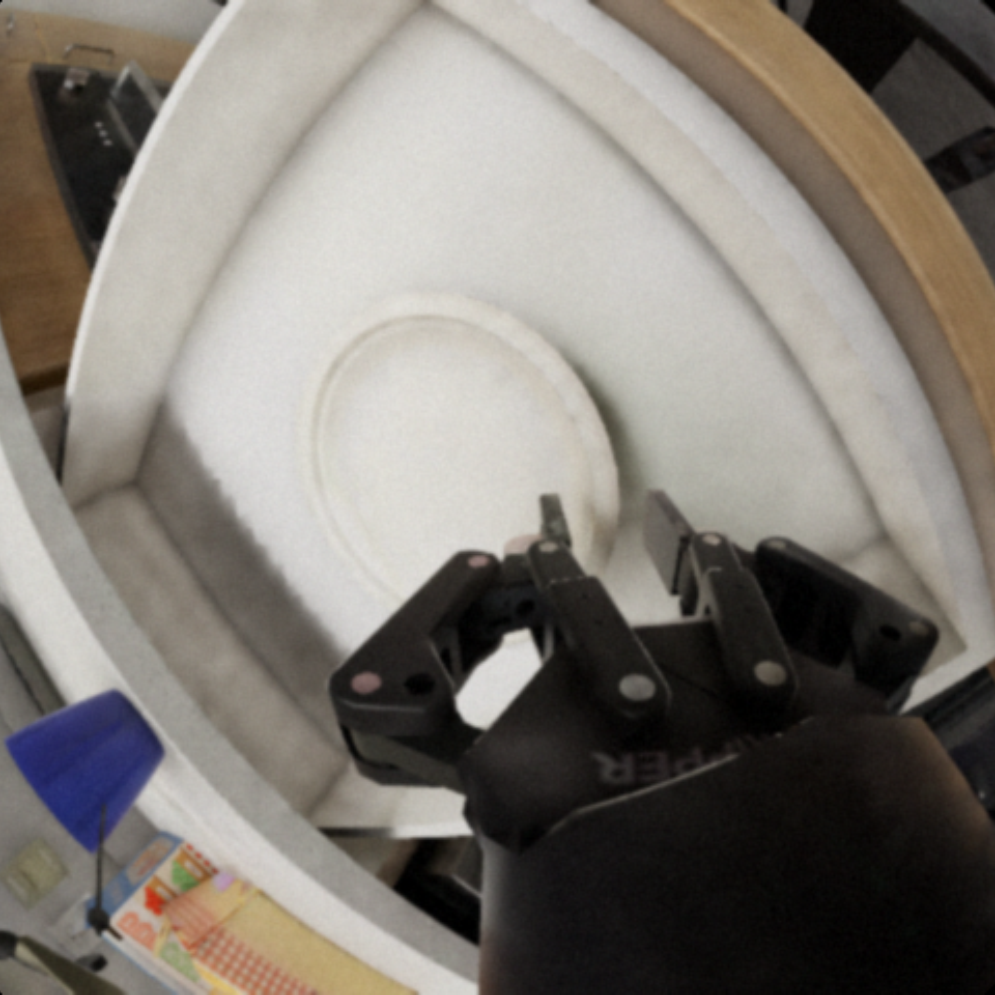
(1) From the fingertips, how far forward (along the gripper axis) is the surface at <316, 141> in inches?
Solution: 4.7 in
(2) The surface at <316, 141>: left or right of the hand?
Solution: Left
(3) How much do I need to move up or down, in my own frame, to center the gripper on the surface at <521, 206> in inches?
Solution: 4.7 in up
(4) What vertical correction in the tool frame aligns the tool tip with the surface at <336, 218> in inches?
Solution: 5.0 in up
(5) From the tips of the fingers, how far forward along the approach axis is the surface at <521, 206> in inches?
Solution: 3.0 in
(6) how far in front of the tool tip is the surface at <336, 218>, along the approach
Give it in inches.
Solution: 4.4 in
